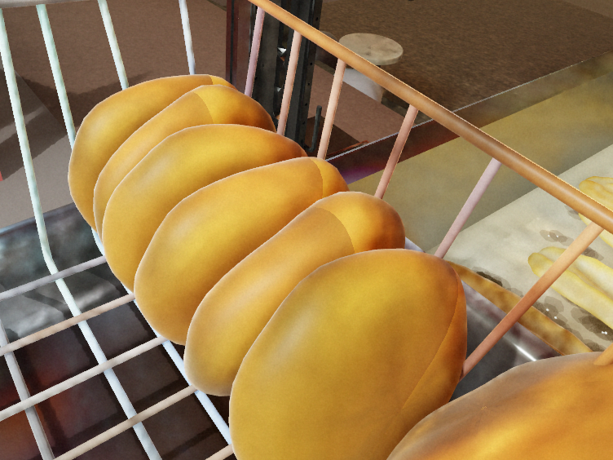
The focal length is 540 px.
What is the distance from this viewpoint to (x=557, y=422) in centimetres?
12.4

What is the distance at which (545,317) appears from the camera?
1.654 feet

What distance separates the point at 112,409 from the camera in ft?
0.746

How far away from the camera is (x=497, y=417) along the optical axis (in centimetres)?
13.8

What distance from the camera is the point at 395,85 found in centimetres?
16.7

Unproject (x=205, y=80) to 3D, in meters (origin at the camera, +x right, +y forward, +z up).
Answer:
(-0.042, 0.225, 0.063)

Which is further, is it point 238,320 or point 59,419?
point 59,419

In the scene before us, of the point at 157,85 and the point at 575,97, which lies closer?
the point at 157,85

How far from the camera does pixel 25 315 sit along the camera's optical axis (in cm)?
25.2

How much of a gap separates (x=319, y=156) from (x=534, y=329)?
1.212 feet

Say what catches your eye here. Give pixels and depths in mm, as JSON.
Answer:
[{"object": "fried cake", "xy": [400, 329], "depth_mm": 148}]

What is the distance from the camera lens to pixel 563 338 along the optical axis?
0.490 meters

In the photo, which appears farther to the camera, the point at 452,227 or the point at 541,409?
the point at 452,227

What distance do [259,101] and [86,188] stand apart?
0.794m

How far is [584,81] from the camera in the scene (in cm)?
59.5

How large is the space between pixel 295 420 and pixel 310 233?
4.9 cm

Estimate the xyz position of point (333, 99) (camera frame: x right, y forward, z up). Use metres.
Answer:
(0.010, 0.196, 0.047)

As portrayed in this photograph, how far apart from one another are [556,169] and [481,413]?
0.625 m
